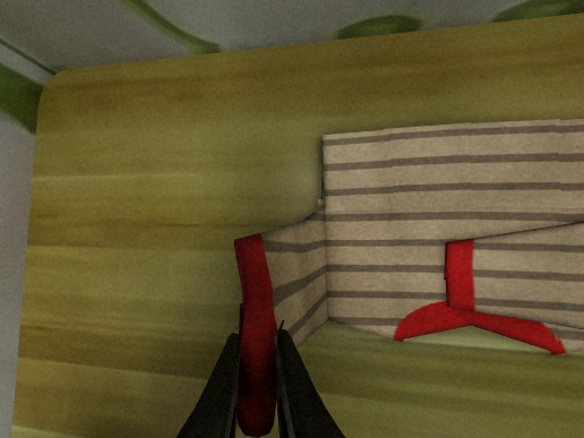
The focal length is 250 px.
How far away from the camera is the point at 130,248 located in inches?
11.20

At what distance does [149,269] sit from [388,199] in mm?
278

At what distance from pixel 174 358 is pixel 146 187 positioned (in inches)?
8.00

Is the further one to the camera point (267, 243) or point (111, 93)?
point (111, 93)

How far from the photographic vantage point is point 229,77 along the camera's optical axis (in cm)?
28.2

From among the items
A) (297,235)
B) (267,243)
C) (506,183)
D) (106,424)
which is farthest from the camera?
(106,424)

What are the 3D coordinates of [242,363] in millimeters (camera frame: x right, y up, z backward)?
(-17, -47, -82)

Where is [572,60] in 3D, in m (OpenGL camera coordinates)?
(0.269, 0.156, -0.262)

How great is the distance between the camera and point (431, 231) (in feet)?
0.84

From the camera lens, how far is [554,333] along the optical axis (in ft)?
0.83

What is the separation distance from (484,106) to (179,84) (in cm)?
34.0

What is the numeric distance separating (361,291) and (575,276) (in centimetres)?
18.2

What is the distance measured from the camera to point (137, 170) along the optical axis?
0.29 meters

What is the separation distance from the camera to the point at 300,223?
7.83 inches

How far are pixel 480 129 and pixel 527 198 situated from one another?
0.243 ft

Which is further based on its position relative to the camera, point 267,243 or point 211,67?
point 211,67

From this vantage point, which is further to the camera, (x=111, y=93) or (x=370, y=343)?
(x=111, y=93)

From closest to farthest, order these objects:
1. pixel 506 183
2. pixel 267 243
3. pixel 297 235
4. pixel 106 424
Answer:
pixel 267 243, pixel 297 235, pixel 506 183, pixel 106 424

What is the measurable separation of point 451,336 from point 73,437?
44.0 centimetres

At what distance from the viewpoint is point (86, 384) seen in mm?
284

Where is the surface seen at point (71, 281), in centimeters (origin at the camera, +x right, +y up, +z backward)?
(-28.0, -7.8, -28.8)

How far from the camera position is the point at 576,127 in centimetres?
24.3

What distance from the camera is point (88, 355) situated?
28.4 cm
